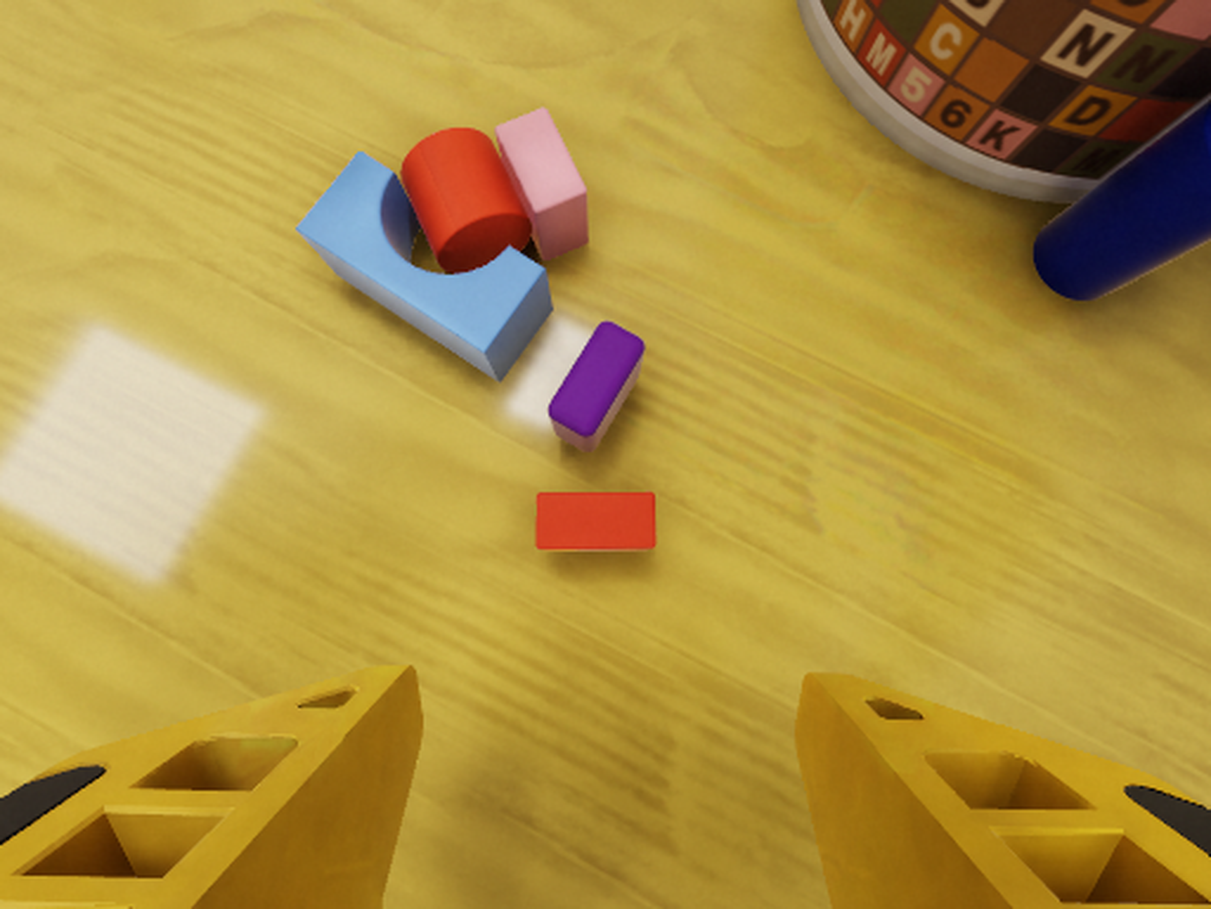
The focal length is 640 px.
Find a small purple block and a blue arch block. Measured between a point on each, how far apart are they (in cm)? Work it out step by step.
Small purple block: pixel (594, 394), depth ≈ 15.9 cm
Blue arch block: pixel (486, 330), depth ≈ 16.2 cm
Difference across the image ≈ 3.2 cm
Depth difference = 16.2 - 15.9 = 0.3 cm
Straight-line distance = sqrt(difference across the image^2 + depth difference^2) = sqrt(3.2^2 + 0.3^2) = 3.2 cm
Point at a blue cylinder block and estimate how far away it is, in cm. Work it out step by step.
Position in the image: (1157, 226)
Opposite edges: (1113, 173), (1176, 257)
Apparent span = sqrt((1176 - 1113)^2 + (257 - 173)^2) = 105 px
True span ≈ 2.7 cm
Distance = focal length * true span / apparent span = 640 * 2.7 / 105 = 16.5 cm
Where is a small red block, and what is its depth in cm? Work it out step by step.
Position in the image: (620, 512)
Opposite edges: (534, 521), (655, 521)
Apparent span = 655 - 534 = 121 px
True span ≈ 2.9 cm
Distance = focal length * true span / apparent span = 640 * 2.9 / 121 = 15.3 cm
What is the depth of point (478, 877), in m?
0.168
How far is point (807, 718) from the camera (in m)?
0.087
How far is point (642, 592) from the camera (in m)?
0.180
